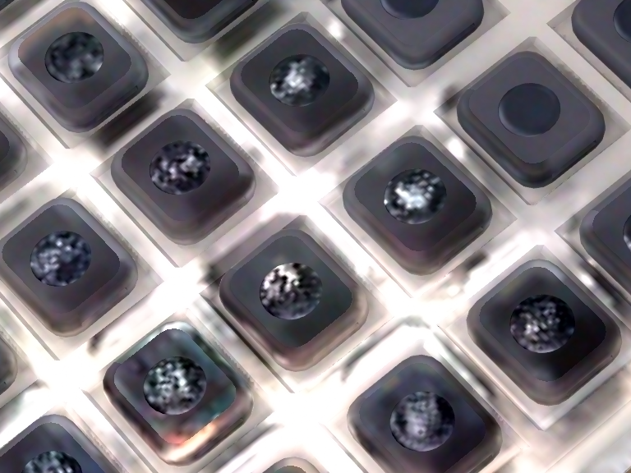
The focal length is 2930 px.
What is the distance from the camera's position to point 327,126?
42.81 inches

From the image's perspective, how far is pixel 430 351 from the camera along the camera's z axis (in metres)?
1.05

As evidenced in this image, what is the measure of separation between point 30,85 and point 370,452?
0.20 m

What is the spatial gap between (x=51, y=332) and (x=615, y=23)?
0.24m

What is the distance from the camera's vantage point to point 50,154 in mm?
1108

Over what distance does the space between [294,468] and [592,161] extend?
0.16 metres

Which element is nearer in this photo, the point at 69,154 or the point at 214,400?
the point at 214,400

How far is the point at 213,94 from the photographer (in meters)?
1.11

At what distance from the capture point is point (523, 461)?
40.02 inches

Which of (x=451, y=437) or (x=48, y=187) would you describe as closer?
(x=451, y=437)

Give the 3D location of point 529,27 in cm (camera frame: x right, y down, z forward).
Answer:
(8.1, -7.9, 110.4)

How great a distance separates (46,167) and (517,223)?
0.598 ft

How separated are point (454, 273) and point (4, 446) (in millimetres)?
173

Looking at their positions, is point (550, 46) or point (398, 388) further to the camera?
point (550, 46)

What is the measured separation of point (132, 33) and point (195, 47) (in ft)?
0.08

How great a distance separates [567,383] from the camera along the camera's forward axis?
40.34 inches

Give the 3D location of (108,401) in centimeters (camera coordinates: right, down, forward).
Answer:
(-7.5, 6.0, 105.9)

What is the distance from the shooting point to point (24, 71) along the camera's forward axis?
1118 mm

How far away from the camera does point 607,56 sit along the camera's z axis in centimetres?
108.6

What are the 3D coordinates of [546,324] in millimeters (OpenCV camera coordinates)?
(82, 31, 1034)

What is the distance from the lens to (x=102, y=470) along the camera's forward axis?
1.03m
